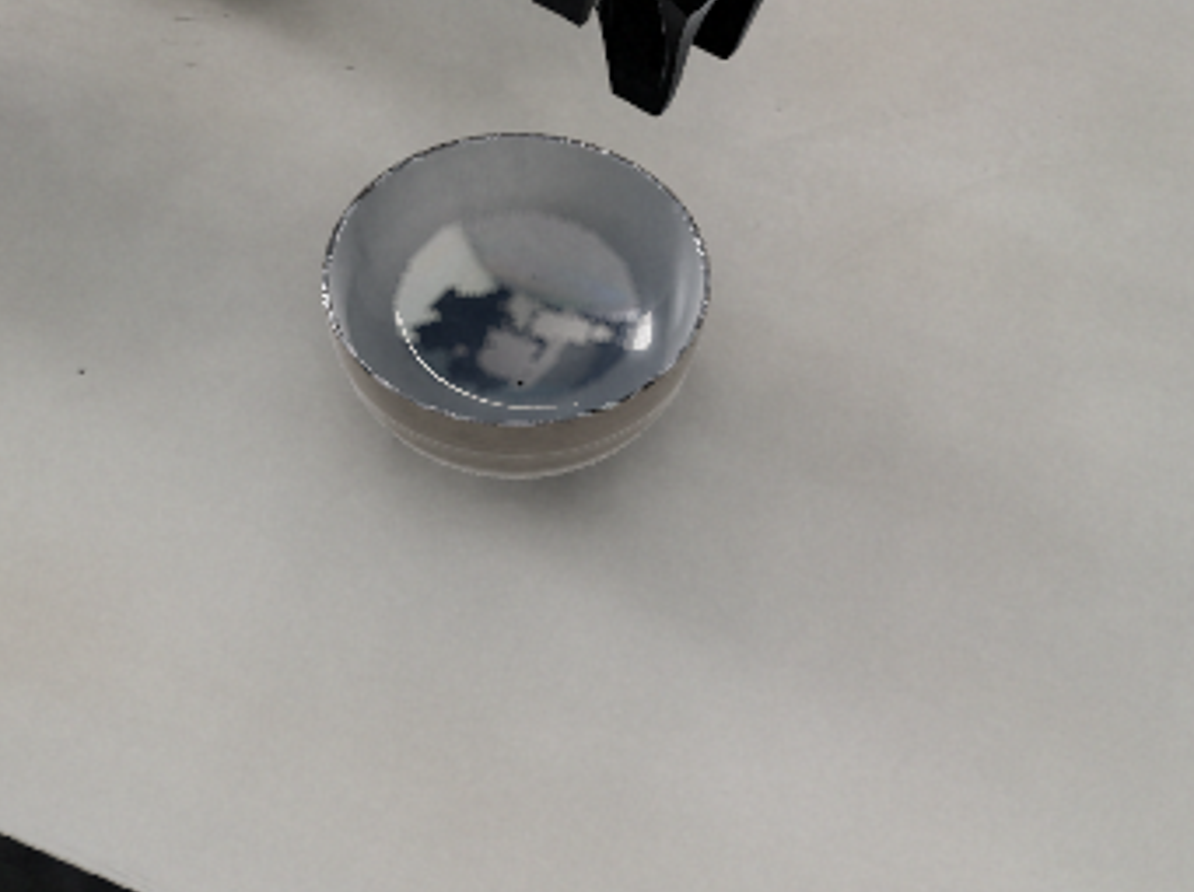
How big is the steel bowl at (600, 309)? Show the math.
Actual span ≈ 14.0 cm
Opposite edges: (325, 306), (707, 306)
Span in the image = 707 - 325 = 382 px
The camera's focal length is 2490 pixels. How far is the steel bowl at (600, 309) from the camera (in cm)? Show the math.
Distance from the camera = focal length * actual span / span in the image = 2490 * 14.0 / 382 = 91.3 cm
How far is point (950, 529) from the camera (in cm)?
92.2
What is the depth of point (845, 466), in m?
0.939
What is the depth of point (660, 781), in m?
0.861
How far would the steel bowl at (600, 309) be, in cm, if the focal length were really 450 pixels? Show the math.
Distance from the camera = focal length * actual span / span in the image = 450 * 14.0 / 382 = 16.5 cm
